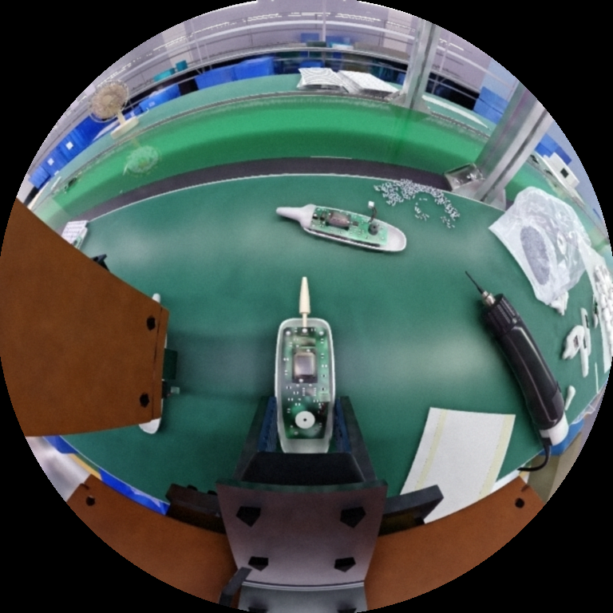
how far do my fingers have to go to hit the clear plastic bag at [532, 245], each way -> right: 28.0 cm; up: 12.9 cm; forward: 6.1 cm
